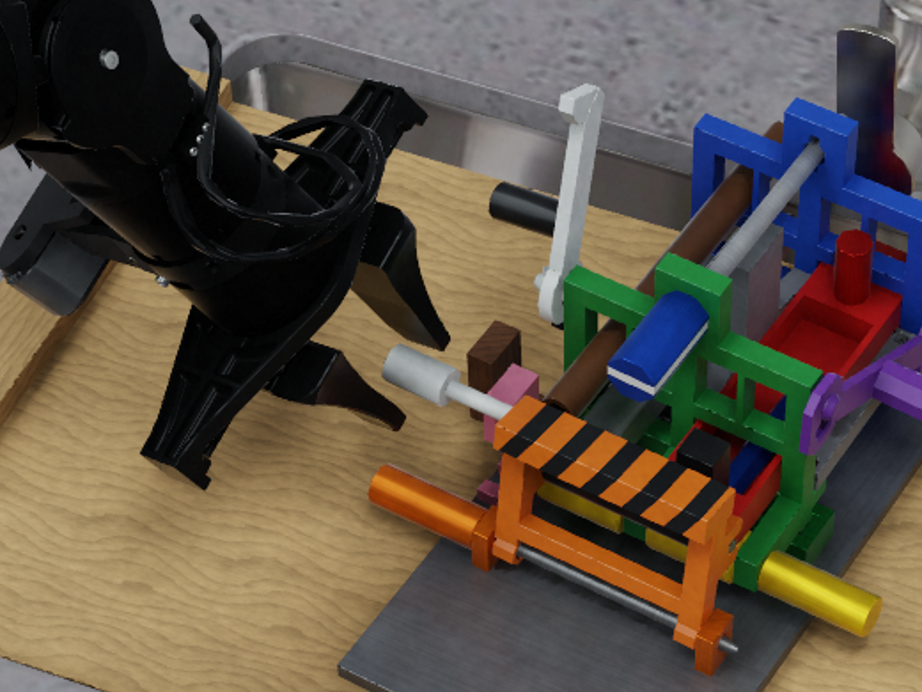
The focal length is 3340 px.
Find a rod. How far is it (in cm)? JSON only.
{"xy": [419, 510], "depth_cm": 130.6}
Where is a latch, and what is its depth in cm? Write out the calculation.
Pixel: (580, 110)
Edge pixels: (491, 193), (586, 205)
Size in the image = sqrt((586 - 491)^2 + (205 - 193)^2) = 96 px
True size: about 3.8 cm
Depth = focal length * true size / size in the image = 3340 * 3.8 / 96 = 132.2 cm
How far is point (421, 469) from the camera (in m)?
1.354
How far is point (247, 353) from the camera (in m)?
1.201
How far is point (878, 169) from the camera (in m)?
1.372
